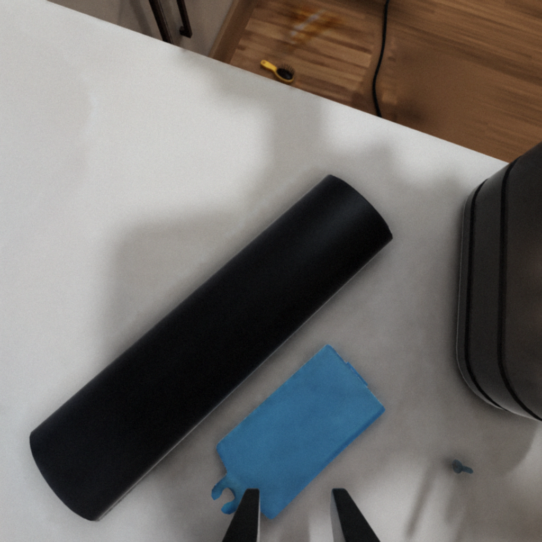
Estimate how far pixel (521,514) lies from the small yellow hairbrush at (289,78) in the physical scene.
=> 108.6 centimetres
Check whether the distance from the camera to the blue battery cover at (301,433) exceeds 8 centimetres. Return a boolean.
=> true
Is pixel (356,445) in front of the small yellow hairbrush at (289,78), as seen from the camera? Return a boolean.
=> true
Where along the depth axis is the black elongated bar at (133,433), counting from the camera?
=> 10.7 centimetres
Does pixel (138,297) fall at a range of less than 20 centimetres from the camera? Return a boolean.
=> true
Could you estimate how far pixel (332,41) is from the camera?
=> 100.6 centimetres
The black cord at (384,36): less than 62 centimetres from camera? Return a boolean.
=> false
